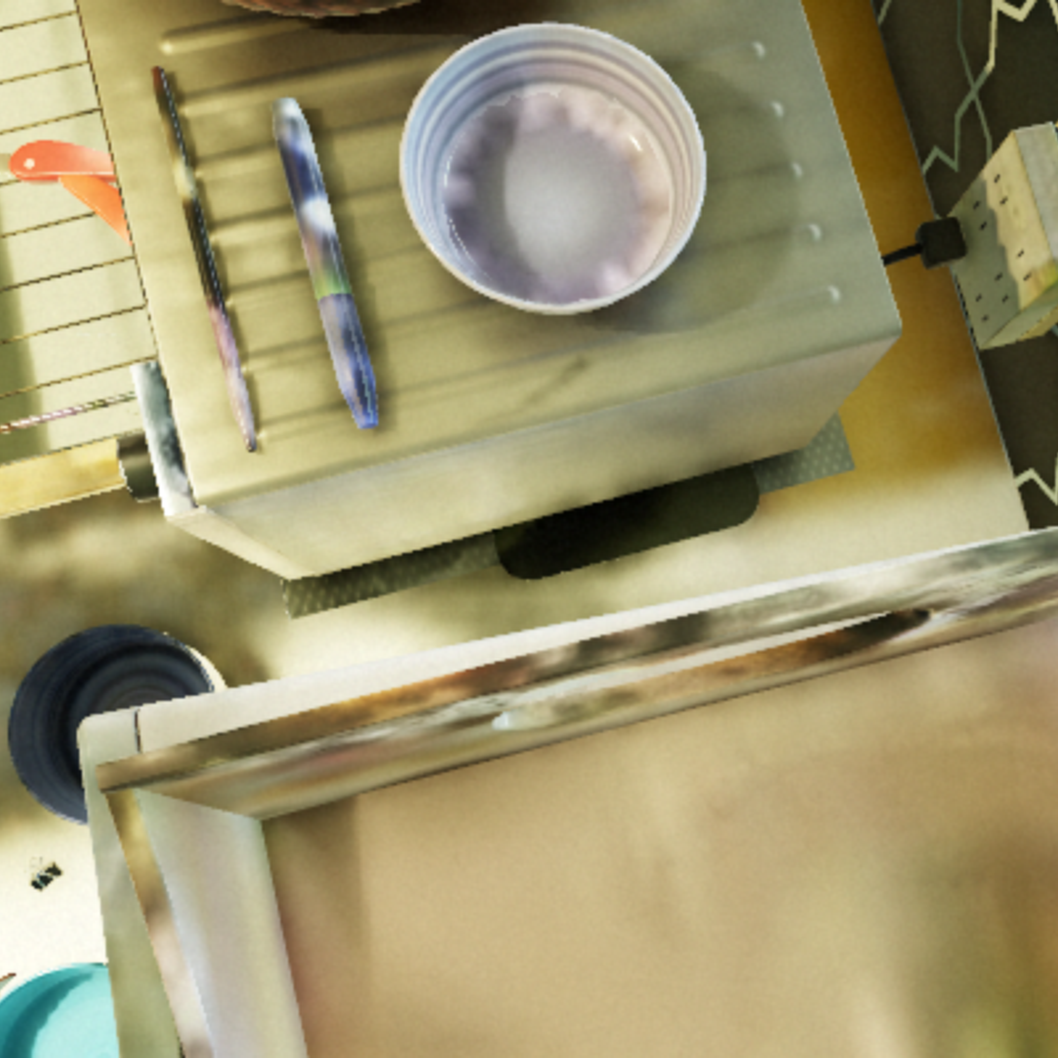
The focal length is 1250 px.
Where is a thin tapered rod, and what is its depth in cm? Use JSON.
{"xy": [175, 157], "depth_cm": 50.4}
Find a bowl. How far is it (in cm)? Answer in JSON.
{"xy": [548, 154], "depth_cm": 52.4}
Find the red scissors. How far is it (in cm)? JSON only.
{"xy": [96, 167], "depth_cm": 61.2}
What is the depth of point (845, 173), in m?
0.541
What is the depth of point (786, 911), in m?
0.434
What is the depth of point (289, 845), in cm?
42.0
